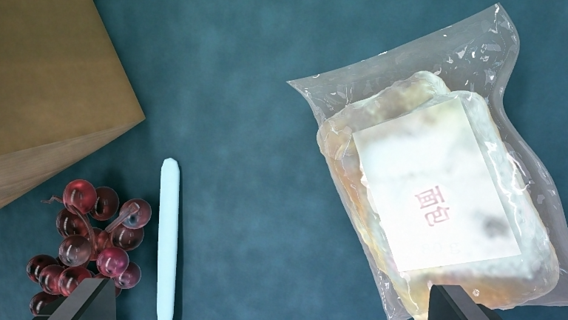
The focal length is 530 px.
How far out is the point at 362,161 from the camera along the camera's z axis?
9.15 inches

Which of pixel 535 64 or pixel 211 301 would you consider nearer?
pixel 535 64

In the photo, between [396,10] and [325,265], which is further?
[325,265]

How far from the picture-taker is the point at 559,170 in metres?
0.25

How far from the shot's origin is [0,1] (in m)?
0.27

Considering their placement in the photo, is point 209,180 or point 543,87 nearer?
point 543,87

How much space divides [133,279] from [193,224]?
5.1 cm

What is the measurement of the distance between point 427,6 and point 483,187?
0.310ft

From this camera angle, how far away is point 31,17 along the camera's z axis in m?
0.28

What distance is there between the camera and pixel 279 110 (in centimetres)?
29.7

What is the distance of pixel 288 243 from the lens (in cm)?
31.5

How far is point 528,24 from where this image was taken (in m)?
0.24

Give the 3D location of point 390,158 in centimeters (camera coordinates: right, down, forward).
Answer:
(4.5, -0.1, 22.7)

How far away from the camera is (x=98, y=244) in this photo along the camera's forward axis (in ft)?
1.14

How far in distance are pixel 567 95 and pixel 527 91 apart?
1.7cm

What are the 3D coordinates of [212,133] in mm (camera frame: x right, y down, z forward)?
(-43, -16, 319)

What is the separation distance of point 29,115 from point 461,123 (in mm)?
202

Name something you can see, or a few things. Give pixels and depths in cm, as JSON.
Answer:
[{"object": "grapes", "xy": [58, 270], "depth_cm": 33.4}, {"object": "toothbrush", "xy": [166, 184], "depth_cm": 33.3}, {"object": "bread snack", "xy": [457, 150], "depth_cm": 21.4}]
